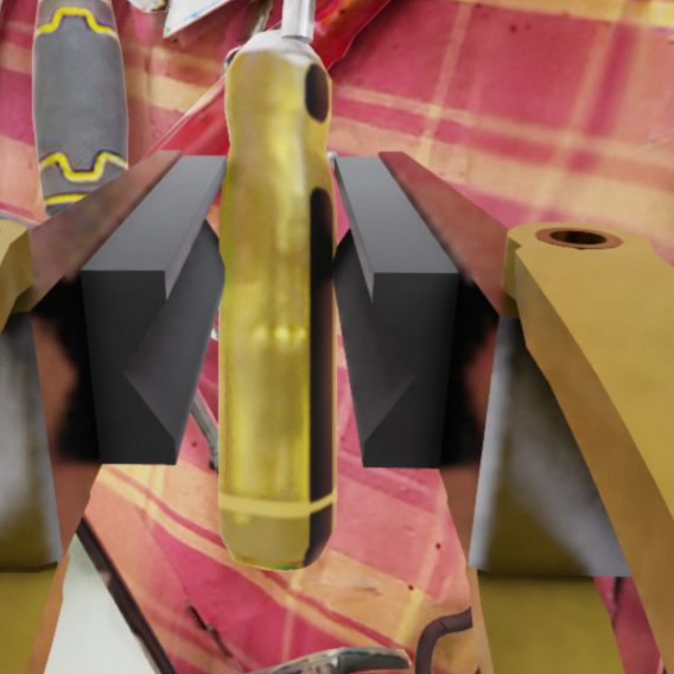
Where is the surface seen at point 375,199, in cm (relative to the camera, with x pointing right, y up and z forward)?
(0.5, 1.7, 9.5)

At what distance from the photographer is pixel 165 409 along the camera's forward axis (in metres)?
0.073

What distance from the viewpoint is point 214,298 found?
0.109 metres

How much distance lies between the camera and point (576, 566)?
0.201 ft

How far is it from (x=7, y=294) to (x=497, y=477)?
3.8cm

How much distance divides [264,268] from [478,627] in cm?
7.5

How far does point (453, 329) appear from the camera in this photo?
0.068 meters

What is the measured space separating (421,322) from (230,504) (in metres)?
0.070

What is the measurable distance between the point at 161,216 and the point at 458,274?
0.036 meters

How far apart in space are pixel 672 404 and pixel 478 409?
0.092 feet

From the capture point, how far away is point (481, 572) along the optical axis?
0.062 m

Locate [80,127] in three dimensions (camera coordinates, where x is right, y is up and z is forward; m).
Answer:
(-0.090, 0.073, 0.253)

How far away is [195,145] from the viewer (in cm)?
24.2

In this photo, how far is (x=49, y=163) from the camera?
10.07 inches

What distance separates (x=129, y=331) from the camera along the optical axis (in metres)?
0.067

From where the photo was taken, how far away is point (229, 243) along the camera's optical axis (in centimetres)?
12.5

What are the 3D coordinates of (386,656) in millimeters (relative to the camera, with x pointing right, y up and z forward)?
(12, -83, 193)
